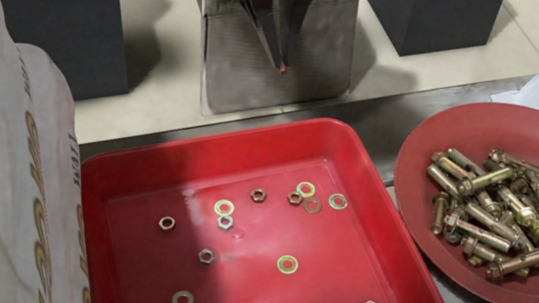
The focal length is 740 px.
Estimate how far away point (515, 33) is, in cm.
111.9
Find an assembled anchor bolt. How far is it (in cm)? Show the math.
Location: (508, 234)
Edge pixels: (470, 202), (525, 247)
Size in pixels = sqrt((525 - 470)^2 + (247 - 202)^2) = 71 px
Real size ≈ 5.5 cm
Depth = focal length * real size / size in pixels = 740 * 5.5 / 71 = 57.3 cm
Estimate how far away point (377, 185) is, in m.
0.603
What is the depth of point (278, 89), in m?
0.936
